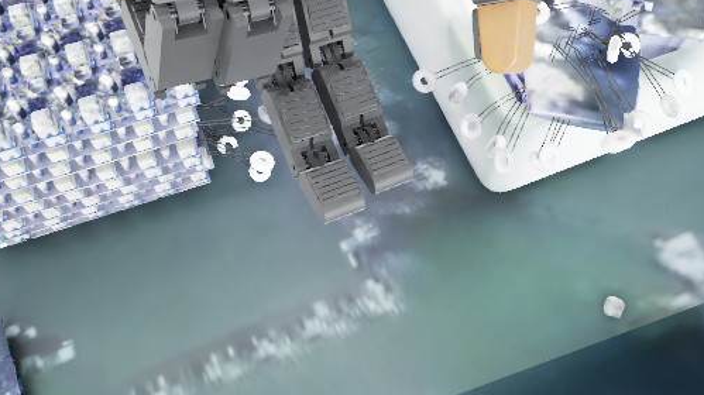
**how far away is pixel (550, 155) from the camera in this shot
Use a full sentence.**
From the lens, pixel (550, 155) is about 510mm away.

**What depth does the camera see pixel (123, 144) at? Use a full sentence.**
The image puts pixel (123, 144) at a depth of 456mm.

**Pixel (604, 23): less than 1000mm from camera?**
Yes

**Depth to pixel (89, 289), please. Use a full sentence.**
The range from the camera to pixel (89, 289) is 512mm.

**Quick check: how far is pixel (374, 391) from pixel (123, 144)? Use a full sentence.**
distance from pixel (374, 391) to pixel (123, 144) is roughly 238mm

